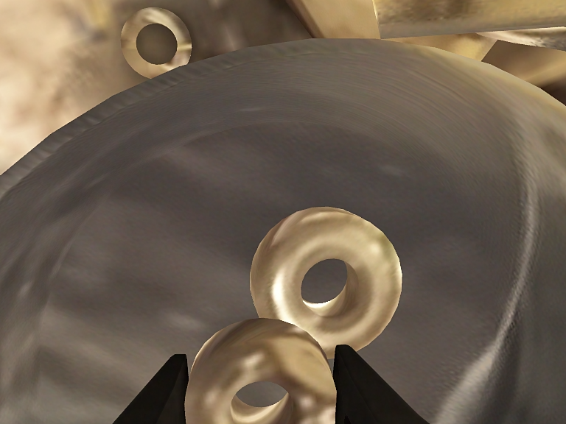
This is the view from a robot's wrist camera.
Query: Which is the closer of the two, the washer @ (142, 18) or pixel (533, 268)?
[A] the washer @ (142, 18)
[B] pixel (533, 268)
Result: B
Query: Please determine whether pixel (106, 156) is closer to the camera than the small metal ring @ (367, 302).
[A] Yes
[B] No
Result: A
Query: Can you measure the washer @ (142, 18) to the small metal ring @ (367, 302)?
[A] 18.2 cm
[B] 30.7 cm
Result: A
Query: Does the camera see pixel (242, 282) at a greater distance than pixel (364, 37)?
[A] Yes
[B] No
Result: B
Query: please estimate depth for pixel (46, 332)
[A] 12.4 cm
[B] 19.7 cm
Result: A
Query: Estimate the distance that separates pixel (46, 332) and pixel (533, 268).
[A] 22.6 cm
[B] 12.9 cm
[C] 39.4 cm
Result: B
